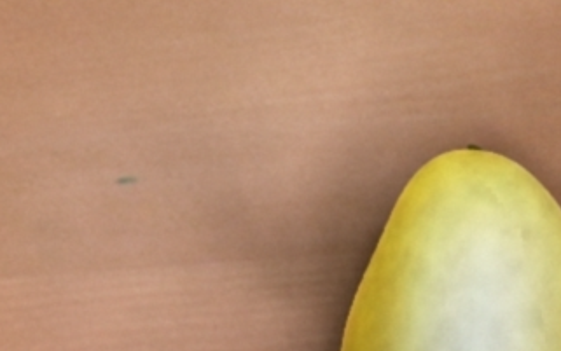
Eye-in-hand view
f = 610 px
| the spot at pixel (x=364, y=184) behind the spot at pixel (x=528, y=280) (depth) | 0.058 m. |
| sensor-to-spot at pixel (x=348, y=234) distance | 0.181 m. |
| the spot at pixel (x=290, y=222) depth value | 0.183 m. |
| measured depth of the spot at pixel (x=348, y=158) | 0.180 m. |
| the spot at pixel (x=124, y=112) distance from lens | 0.189 m. |
